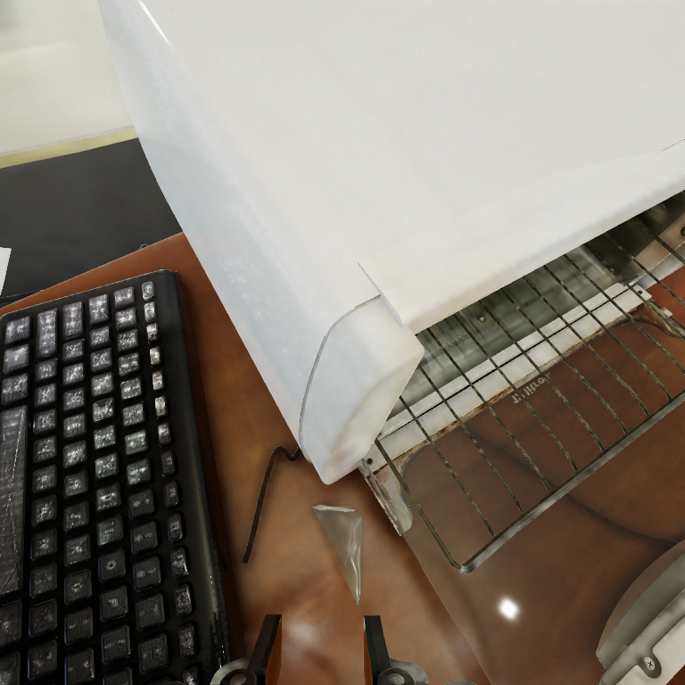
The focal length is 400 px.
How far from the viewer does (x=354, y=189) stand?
113mm

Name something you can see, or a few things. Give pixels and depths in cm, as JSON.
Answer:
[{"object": "thin dark cable", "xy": [250, 542], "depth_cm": 24.8}]

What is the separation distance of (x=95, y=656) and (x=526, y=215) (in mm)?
287

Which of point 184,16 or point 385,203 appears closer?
point 385,203

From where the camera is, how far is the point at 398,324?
97 millimetres

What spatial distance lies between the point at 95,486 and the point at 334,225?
9.34 inches

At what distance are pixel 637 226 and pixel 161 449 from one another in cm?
37.6

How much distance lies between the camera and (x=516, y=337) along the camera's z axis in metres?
0.30

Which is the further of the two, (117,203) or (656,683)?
(117,203)

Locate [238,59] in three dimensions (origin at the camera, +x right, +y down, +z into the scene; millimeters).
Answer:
(-36, -98, 137)

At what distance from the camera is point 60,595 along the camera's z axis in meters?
0.22

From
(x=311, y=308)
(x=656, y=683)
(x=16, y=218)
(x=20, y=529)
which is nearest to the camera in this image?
(x=311, y=308)

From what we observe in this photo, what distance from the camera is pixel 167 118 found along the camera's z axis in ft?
0.50

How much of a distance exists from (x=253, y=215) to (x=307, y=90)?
0.171 feet

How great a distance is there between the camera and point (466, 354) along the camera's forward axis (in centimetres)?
29.1

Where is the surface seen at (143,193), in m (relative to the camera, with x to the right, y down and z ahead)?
(-0.706, -0.529, 1.400)

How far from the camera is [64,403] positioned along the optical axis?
26.5 centimetres

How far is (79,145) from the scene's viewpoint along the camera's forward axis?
1483mm
